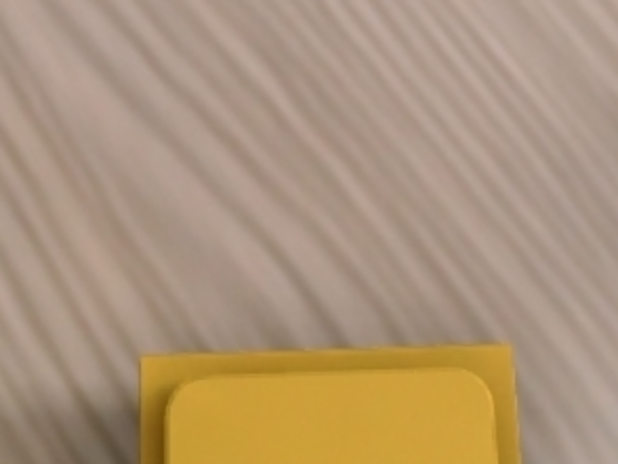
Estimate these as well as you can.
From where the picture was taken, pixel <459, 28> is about 15.0 cm away.
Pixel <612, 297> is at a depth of 14.1 cm.
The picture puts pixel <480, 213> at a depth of 14.4 cm.
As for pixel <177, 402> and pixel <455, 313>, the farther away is pixel <455, 313>.
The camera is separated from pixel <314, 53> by 14.9 cm.
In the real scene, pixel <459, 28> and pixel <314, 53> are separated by 1.8 cm, point to point.
